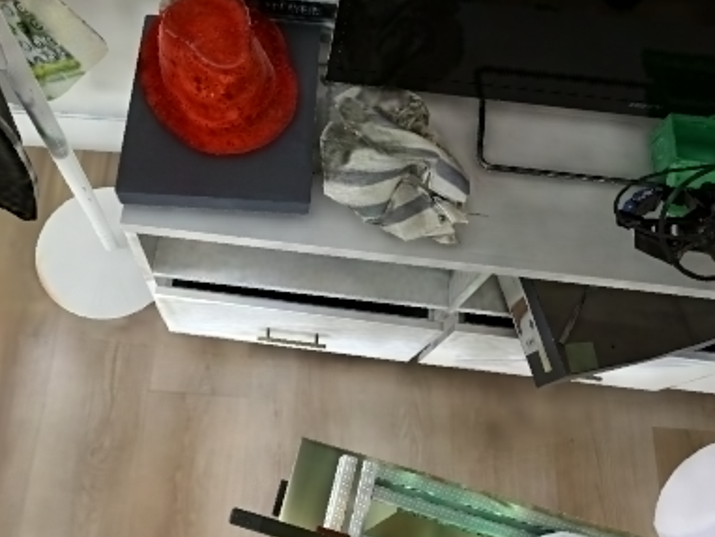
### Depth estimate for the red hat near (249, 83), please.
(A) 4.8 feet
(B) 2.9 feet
B

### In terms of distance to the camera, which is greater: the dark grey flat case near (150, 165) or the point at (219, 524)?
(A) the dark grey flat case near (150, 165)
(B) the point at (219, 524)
B

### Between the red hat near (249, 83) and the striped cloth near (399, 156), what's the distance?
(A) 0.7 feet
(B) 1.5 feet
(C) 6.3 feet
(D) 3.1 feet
A

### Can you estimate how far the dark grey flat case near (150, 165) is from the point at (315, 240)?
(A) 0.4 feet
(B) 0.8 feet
B

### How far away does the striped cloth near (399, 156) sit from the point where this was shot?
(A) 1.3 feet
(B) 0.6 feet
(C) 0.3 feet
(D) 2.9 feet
D

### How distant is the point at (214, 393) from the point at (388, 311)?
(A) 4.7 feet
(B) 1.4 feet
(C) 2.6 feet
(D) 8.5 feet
B

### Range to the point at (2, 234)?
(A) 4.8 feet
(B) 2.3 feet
A

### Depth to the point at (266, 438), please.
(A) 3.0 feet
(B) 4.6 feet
B

